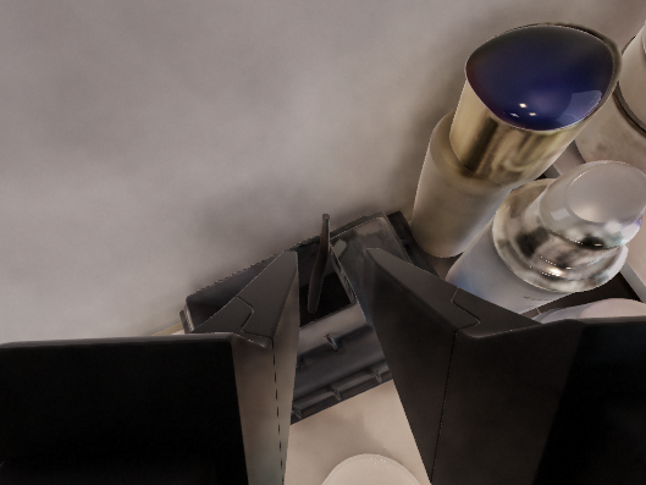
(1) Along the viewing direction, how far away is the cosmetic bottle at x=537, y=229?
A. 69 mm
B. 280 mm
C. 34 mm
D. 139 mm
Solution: D
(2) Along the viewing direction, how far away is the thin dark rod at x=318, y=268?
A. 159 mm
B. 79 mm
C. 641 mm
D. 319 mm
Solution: A
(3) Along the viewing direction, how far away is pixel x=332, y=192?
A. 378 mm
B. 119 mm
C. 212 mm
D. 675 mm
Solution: C
